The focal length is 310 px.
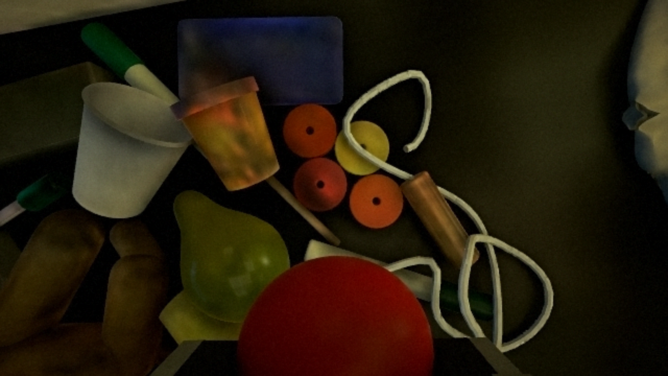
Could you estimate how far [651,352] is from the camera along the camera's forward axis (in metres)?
0.213

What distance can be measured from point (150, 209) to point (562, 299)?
294mm

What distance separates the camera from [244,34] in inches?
7.75

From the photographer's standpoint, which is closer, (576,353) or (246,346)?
(246,346)

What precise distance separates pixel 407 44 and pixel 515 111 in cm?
8.7

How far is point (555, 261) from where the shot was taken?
213 millimetres

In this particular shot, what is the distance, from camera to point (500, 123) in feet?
0.694

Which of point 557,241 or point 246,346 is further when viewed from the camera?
point 557,241

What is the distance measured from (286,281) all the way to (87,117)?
0.149 metres

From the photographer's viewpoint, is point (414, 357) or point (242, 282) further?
point (242, 282)

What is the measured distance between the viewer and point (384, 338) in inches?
2.38

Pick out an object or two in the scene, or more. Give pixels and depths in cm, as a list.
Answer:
- green toy pear (210, 233): 16.5 cm
- yellow-orange tapered container (231, 112): 16.0 cm
- white cup (138, 121): 19.6 cm
- red disc (306, 174): 20.3 cm

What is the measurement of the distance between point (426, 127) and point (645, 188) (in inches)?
6.18

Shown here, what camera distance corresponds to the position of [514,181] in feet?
0.696

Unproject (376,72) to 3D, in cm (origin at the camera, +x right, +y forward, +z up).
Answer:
(2.9, 21.2, 8.0)

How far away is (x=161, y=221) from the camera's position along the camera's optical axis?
0.711ft

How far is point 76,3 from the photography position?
18.7cm

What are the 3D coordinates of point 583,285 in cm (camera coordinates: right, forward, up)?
(17.3, 21.3, -6.8)
